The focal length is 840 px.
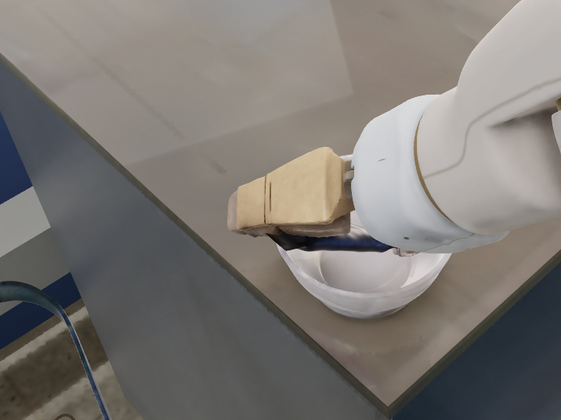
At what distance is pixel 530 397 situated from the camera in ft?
2.666

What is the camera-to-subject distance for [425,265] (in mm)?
611

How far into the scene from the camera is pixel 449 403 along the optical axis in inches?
32.05

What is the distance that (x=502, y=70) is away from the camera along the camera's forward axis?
0.363 meters

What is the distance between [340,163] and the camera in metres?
0.478

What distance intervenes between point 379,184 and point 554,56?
12.8cm

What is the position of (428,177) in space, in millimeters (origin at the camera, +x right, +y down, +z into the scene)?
(74, -16, 419)

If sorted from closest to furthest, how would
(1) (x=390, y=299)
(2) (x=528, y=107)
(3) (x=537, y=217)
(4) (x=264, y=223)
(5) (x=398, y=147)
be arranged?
(2) (x=528, y=107), (3) (x=537, y=217), (5) (x=398, y=147), (4) (x=264, y=223), (1) (x=390, y=299)

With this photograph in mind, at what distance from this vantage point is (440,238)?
1.481 feet

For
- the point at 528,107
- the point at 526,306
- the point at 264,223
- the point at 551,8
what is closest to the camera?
the point at 551,8

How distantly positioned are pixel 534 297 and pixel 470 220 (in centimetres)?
50.7

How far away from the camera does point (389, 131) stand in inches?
17.51

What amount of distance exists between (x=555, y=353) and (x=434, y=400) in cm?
13.5

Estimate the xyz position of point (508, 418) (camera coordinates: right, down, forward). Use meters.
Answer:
(0.218, 0.200, 0.800)

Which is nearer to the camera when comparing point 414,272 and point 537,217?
point 537,217

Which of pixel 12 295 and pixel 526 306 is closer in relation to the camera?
pixel 12 295

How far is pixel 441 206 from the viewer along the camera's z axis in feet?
1.381

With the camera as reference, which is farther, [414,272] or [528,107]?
[414,272]

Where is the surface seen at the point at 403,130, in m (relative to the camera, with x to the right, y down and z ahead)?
(0.064, -0.042, 0.437)

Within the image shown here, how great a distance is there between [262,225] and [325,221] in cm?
5.1

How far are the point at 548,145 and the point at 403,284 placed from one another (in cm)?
25.2

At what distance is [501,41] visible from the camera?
1.189 ft

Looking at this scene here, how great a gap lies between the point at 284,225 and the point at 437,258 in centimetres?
14.3
